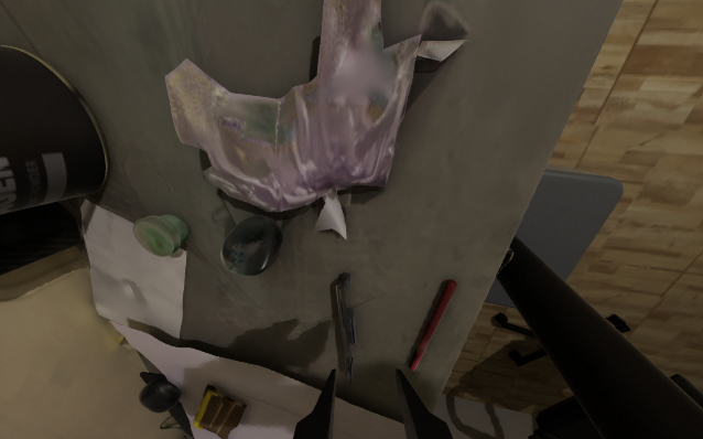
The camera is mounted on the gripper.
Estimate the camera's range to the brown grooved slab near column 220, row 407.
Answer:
368 mm
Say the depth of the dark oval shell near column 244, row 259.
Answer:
178 mm
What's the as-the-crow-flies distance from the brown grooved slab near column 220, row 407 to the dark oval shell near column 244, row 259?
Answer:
370 mm
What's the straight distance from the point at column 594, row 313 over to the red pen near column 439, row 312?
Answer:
474 mm
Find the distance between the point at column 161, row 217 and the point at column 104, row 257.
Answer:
152 mm
